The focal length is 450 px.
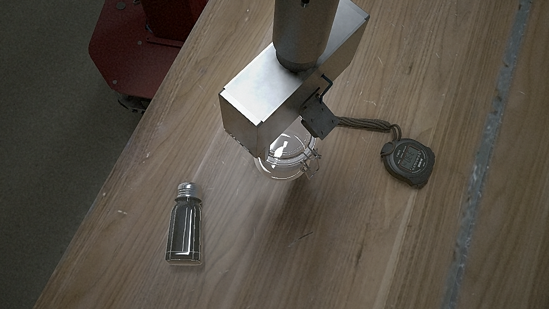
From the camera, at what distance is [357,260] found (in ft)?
1.92

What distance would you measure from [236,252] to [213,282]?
4.7cm

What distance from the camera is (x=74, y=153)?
5.095ft

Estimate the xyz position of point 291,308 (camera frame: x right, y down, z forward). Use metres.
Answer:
(0.022, 0.192, 0.564)

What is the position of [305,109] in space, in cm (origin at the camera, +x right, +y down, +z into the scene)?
(3.0, -4.3, 43.8)

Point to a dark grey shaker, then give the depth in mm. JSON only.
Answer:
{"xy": [184, 232], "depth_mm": 554}

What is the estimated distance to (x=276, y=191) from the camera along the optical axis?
615 mm

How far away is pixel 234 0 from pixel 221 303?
0.46 m

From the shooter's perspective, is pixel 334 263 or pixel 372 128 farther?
pixel 372 128

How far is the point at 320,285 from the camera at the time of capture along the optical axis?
574 mm

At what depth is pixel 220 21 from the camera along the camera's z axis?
2.318 ft

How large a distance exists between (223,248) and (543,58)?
556 millimetres

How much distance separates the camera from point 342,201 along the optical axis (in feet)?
2.01

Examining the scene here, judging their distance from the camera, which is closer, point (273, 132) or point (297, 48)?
point (297, 48)

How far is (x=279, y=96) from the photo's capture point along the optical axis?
365mm

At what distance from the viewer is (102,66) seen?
4.272 feet

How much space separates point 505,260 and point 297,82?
0.41m

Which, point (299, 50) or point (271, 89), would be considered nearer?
point (299, 50)
